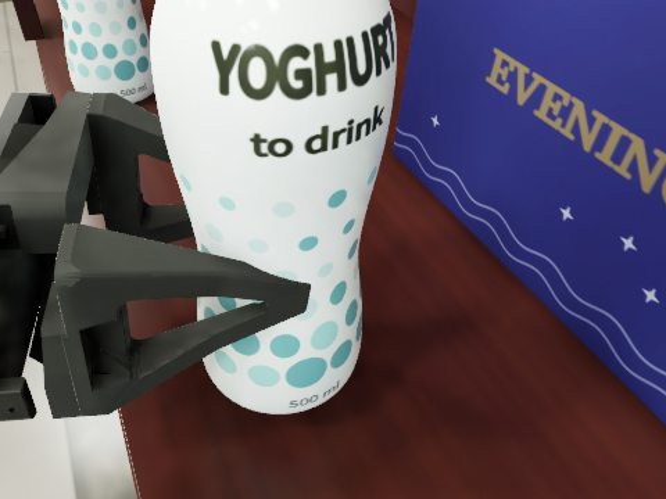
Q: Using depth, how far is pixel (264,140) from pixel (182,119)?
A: 0.9 in
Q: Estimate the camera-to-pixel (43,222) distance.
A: 6.2 in
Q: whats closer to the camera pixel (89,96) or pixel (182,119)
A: Pixel (182,119)
